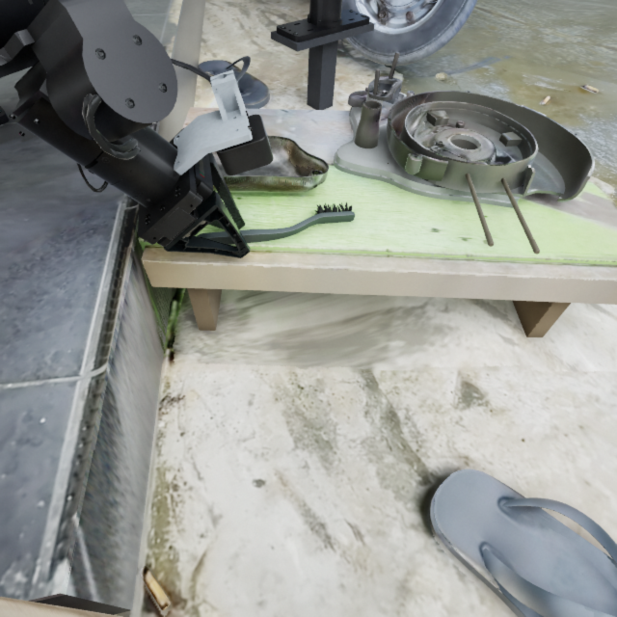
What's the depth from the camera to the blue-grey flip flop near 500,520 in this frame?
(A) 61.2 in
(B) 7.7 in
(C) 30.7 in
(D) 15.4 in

(D) 15.4 in

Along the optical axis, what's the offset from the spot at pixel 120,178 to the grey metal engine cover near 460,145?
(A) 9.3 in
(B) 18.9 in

(A) 9.3 in

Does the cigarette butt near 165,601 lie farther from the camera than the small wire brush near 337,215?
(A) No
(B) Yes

(A) No

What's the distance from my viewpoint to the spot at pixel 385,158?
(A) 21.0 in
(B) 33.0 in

(A) 21.0 in

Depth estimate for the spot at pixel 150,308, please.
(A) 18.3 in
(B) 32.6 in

(A) 18.3 in

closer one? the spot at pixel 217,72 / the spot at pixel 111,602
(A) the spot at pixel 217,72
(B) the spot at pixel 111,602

(B) the spot at pixel 111,602

